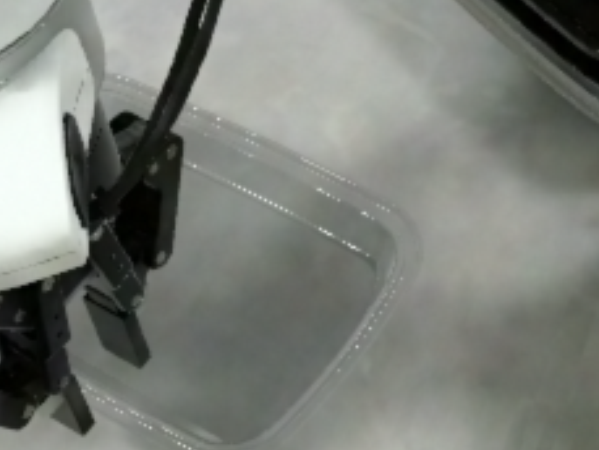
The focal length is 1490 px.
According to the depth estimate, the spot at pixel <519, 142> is 70.5 centimeters from the camera.
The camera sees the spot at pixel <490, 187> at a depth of 69.0 centimeters.
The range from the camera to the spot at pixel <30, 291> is 51.9 centimeters.
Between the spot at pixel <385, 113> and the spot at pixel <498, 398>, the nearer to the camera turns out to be the spot at pixel <498, 398>.
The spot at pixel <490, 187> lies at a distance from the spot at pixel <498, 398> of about 11.4 centimeters.
